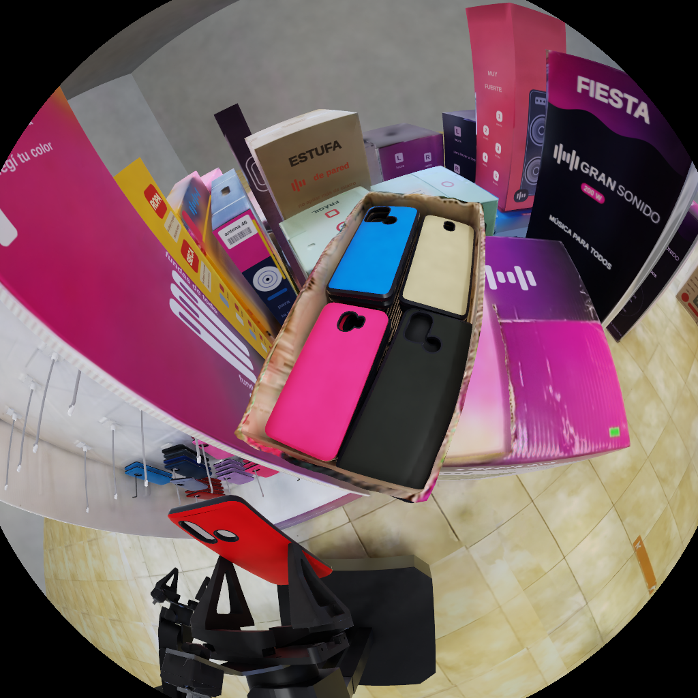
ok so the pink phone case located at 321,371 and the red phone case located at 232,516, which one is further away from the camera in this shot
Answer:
the pink phone case
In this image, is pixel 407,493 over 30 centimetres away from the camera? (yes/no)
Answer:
no
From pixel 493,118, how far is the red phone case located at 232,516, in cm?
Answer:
118.1 centimetres
